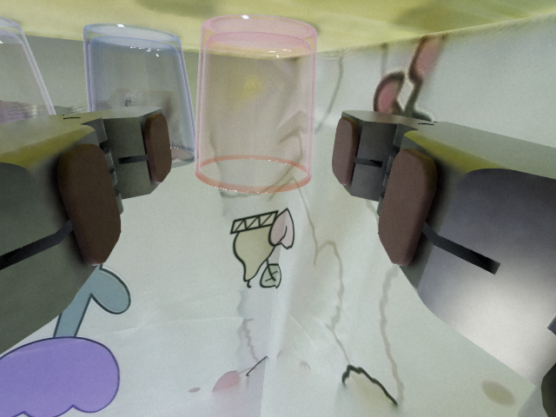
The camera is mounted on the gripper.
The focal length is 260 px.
range to the pink cup located at [233, 105] - 13.5 centimeters
the spot at [392, 193] depth (from camera) - 7.8 centimeters
the spot at [520, 14] depth (from camera) - 11.1 centimeters
closest to lens, the spot at [407, 118] or the spot at [29, 35] - The spot at [407, 118]
the spot at [349, 124] depth from viewpoint - 11.8 centimeters
camera range to the spot at [506, 362] - 5.3 centimeters
measured depth of the spot at [67, 139] - 5.7 centimeters
